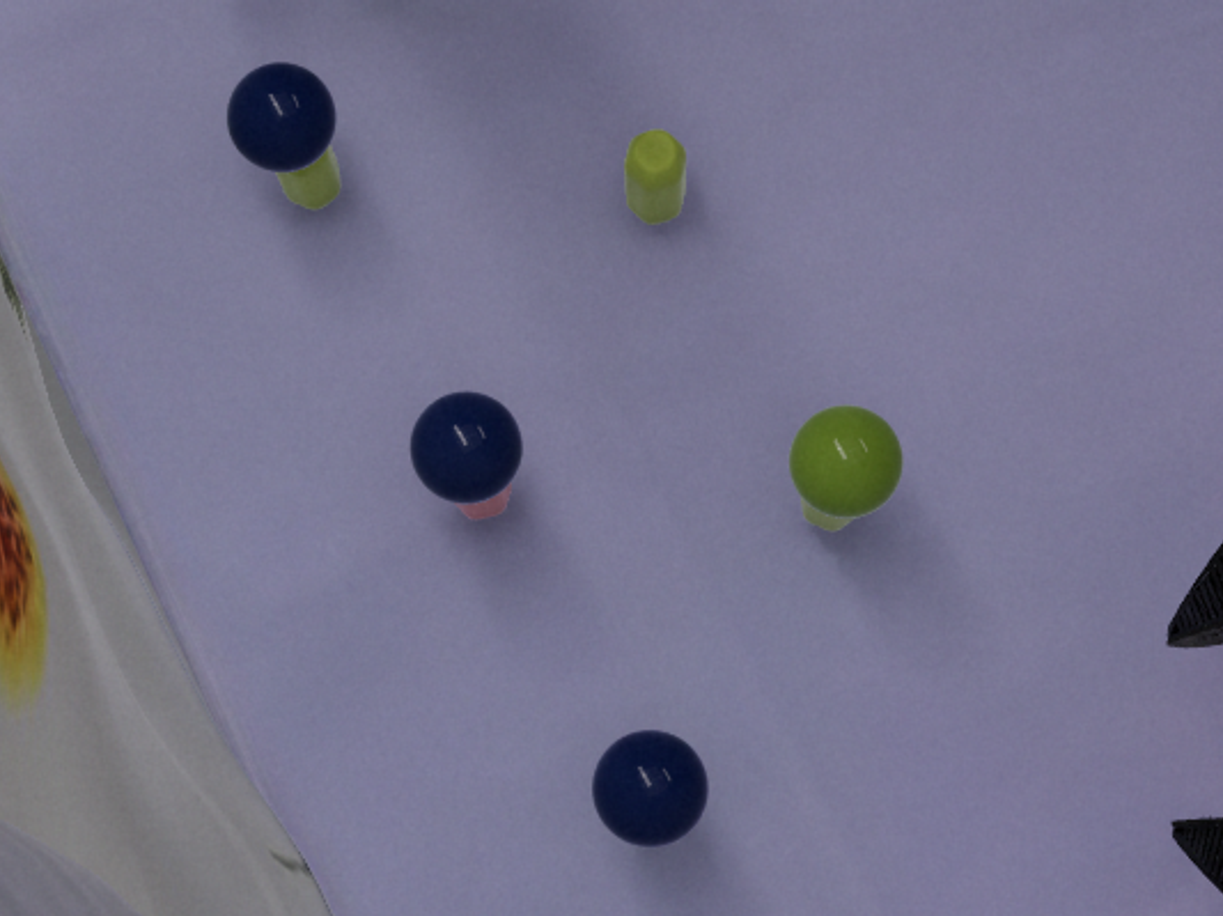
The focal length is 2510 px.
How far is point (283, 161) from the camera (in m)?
0.790
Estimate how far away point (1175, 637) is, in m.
0.702
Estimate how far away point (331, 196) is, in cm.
85.4
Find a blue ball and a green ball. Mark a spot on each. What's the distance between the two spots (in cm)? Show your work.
Blue ball: pixel (466, 448), depth ≈ 75.5 cm
Green ball: pixel (827, 453), depth ≈ 75.1 cm
Offset in the image plane ≈ 10.8 cm
Depth offset = 75.5 - 75.1 = 0.4 cm
Total distance = sqrt(offset in the image plane^2 + depth offset^2) = sqrt(10.8^2 + 0.4^2) = 10.8 cm
